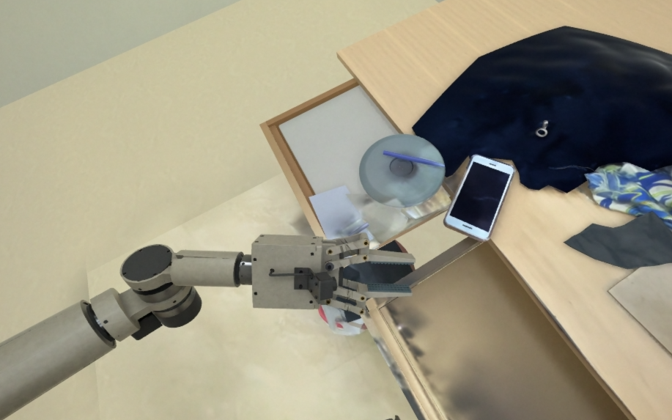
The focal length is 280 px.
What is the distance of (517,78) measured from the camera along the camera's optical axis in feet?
1.85

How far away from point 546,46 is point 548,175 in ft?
1.07

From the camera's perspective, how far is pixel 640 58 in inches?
20.78

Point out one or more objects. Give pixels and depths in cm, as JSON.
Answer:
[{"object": "white paper sheet", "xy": [329, 212], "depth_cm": 57.4}, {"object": "grey reel", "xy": [422, 182], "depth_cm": 52.9}, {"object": "mobile phone", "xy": [478, 218], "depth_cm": 48.3}, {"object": "translucent sheet", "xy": [374, 211], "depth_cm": 55.5}]

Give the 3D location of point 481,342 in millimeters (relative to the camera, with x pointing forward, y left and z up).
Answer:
(492, -263, -240)

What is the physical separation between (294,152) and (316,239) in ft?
1.21

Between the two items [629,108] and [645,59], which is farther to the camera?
[645,59]

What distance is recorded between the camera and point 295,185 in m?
0.61

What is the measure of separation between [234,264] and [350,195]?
0.30 meters

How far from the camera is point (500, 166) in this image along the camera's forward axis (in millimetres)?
513

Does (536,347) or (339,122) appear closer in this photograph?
(536,347)

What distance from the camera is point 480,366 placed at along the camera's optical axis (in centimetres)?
47.8

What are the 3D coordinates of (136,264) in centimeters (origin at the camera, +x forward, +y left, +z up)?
(34.0, 23.8, -6.6)

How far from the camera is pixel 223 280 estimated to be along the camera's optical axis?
33.0 centimetres

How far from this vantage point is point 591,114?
48.1 cm

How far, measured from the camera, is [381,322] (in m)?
0.48

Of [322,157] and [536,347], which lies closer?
[536,347]

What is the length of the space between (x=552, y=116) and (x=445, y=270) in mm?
355
